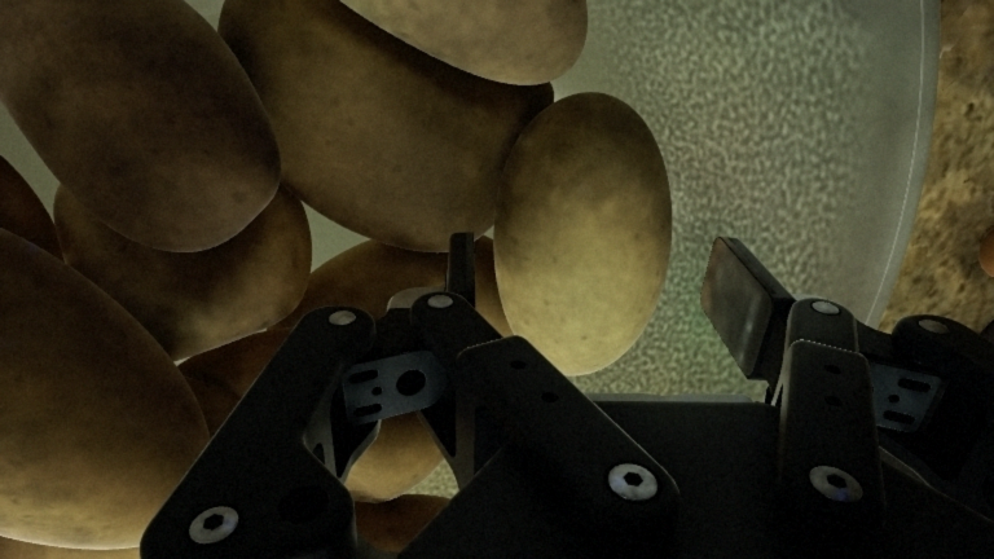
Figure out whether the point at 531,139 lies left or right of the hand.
left
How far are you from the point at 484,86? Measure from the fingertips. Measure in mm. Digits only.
55
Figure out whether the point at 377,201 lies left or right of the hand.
left
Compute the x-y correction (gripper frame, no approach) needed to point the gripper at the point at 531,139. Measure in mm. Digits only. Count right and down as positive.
[-16, -32]
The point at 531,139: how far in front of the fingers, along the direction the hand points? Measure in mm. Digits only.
9
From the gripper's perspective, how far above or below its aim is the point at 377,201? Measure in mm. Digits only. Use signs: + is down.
-14
